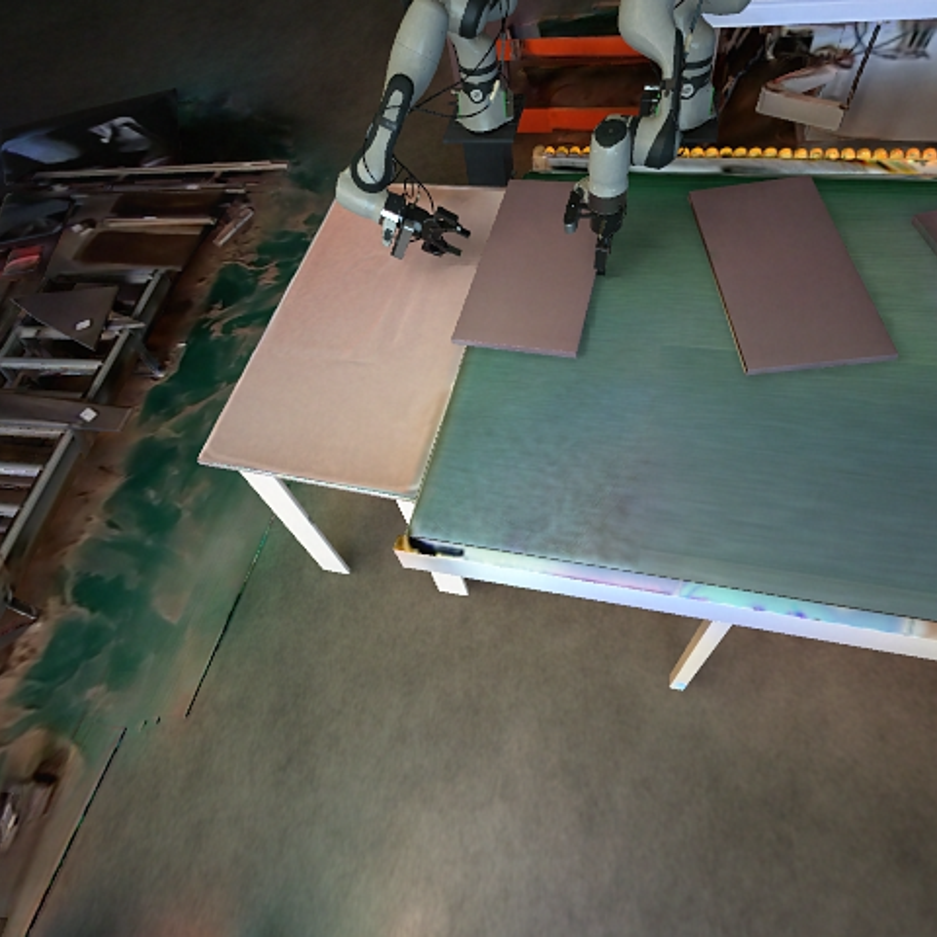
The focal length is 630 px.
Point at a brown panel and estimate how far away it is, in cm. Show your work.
Pixel: (795, 315)
Opposite edges: (720, 299), (850, 256)
Size in the image = √((850 − 720)² + (299 − 256)²) = 137 px
Real size ≈ 32.1 cm
Distance from the camera = focal length × real size / size in the image = 630 × 32.1 / 137 = 147.6 cm
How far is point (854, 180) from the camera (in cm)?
163.2
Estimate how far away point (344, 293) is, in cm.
178.0
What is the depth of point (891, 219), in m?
1.544
